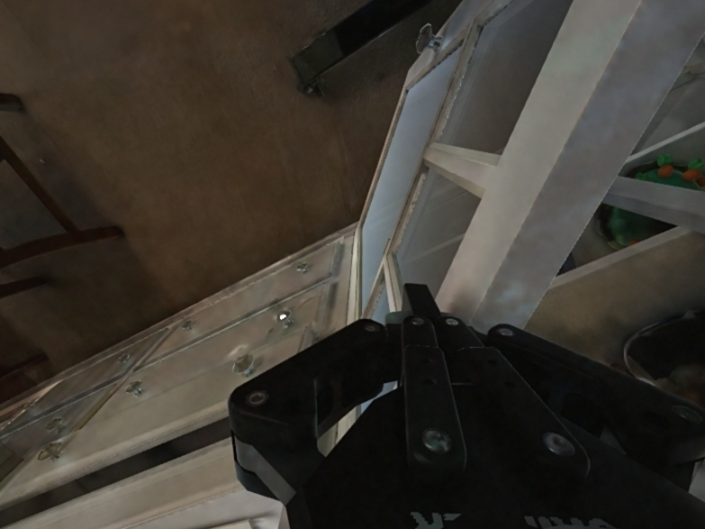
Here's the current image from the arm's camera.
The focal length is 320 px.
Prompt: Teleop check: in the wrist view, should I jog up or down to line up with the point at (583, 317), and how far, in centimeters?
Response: 15.6 down

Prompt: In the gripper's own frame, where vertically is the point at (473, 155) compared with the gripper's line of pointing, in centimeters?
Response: 7.1 up

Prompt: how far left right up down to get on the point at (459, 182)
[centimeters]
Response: 4.1 to the right, then 5.3 up

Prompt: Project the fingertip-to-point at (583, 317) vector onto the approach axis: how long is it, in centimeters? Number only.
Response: 26.4

